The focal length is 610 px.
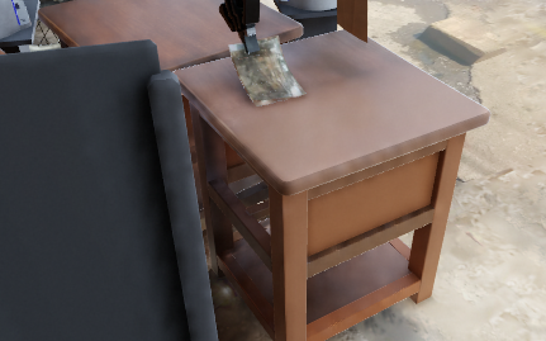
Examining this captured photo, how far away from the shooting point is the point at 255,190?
4.804 feet

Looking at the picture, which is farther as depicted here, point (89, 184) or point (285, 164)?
point (285, 164)

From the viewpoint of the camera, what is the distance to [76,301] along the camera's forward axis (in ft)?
1.62

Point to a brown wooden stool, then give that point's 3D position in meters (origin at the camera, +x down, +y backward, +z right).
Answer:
(364, 188), at (0.029, -0.996, 0.150)

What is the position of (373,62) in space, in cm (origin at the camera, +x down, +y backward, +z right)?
(-19.9, -113.8, 18.7)

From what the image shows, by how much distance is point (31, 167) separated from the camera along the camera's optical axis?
17.63 inches

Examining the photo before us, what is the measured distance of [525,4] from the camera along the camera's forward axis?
8.324 feet

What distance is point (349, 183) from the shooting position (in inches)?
37.35

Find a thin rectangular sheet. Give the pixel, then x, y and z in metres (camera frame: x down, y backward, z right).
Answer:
(269,74), at (-0.163, -1.052, -0.005)

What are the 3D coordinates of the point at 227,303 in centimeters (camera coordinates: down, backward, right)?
(28.4, -130.0, -9.6)

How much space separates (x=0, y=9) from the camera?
1387 mm

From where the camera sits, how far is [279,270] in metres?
1.00

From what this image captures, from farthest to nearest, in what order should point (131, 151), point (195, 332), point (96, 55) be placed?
point (195, 332)
point (131, 151)
point (96, 55)

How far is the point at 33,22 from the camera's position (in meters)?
1.47

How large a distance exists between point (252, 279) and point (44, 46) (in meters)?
1.26

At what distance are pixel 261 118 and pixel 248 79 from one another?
0.10 m

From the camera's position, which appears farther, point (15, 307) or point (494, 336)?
point (494, 336)

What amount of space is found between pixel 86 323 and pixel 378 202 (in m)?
0.63

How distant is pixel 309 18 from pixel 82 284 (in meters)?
1.21
